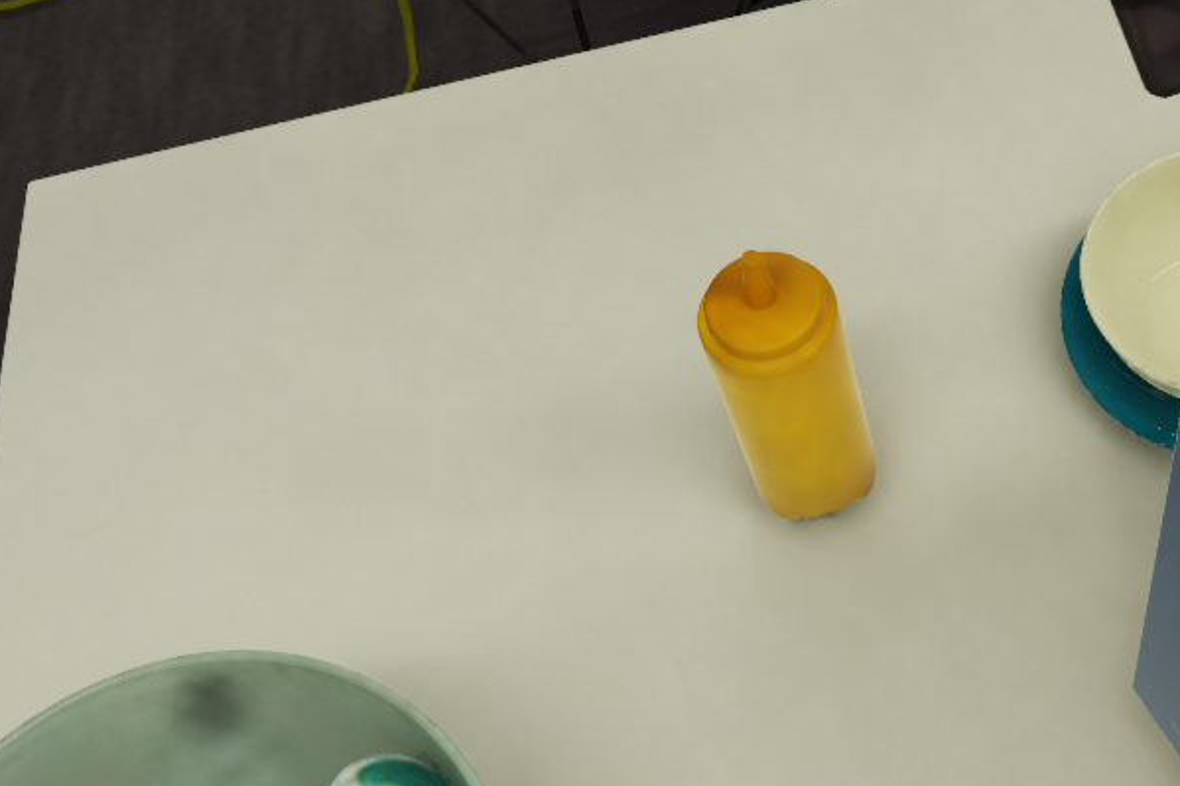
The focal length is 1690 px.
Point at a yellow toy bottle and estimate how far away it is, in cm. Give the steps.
Pixel: (806, 432)
Endpoints: (725, 403), (852, 360)
Size in pixels = √((852 − 725)² + (403 − 360)²) = 134 px
True size ≈ 3.6 cm
Distance from the camera = focal length × true size ÷ size in pixels = 1690 × 3.6 ÷ 134 = 45.4 cm
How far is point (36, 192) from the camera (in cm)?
63.3
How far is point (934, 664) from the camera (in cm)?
47.0
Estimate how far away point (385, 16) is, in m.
1.78
